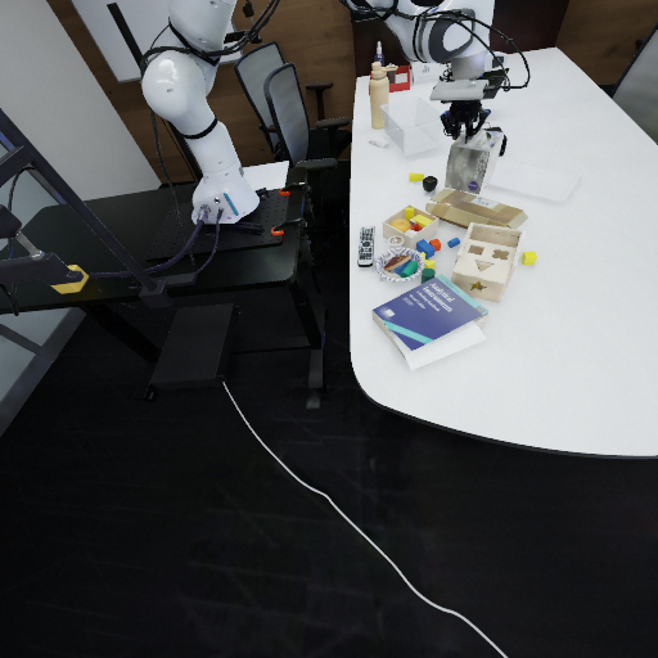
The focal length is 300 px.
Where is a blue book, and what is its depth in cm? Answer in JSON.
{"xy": [454, 306], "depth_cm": 80.2}
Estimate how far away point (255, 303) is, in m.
2.045
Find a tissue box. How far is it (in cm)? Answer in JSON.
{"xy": [485, 149], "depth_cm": 84.5}
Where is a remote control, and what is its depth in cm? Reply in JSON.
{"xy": [368, 237], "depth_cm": 106.9}
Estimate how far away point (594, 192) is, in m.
1.049
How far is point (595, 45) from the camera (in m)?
1.877
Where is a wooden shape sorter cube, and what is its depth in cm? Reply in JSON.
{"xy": [499, 266], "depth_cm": 75.4}
